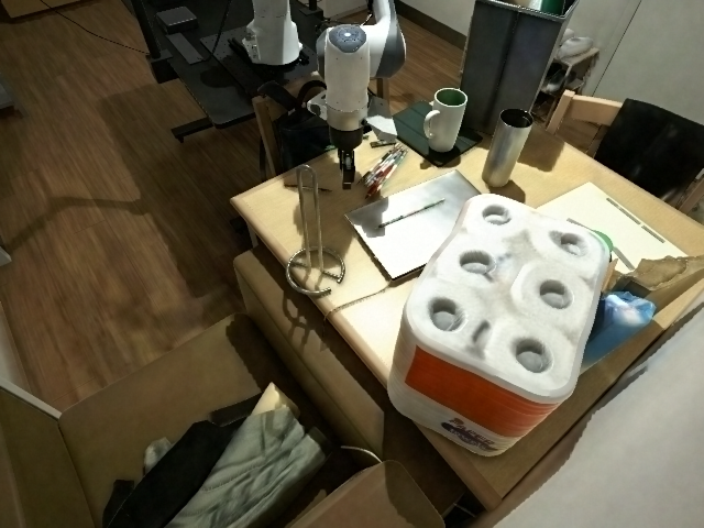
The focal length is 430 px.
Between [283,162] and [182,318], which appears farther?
[182,318]

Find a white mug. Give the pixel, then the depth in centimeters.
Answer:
(442, 112), 111.2 centimeters

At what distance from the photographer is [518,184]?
116.0cm

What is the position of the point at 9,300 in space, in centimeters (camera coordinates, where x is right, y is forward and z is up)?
(-143.6, 179.4, -15.4)

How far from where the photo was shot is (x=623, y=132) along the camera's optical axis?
1.255 m

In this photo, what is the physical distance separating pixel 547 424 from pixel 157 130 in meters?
2.508

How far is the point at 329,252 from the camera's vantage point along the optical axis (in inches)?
39.66

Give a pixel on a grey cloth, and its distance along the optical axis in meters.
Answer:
(241,474), 0.922 meters

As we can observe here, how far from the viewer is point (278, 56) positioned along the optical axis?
4.541ft

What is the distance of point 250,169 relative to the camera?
7.557 ft

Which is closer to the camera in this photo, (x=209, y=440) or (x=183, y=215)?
(x=209, y=440)

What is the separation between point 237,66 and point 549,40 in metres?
0.971

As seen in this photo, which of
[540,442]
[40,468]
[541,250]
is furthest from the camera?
[40,468]

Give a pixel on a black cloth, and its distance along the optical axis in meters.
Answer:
[172,473], 0.911 meters

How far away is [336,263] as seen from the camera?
0.995 metres

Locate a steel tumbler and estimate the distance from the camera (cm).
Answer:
[508, 120], 106.6 cm

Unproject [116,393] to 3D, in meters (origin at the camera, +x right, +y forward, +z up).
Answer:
(-0.614, 1.114, -0.337)

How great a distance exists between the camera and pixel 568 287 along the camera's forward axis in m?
0.608

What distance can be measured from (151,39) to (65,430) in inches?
48.23

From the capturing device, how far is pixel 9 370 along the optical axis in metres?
1.527

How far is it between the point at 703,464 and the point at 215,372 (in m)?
1.090
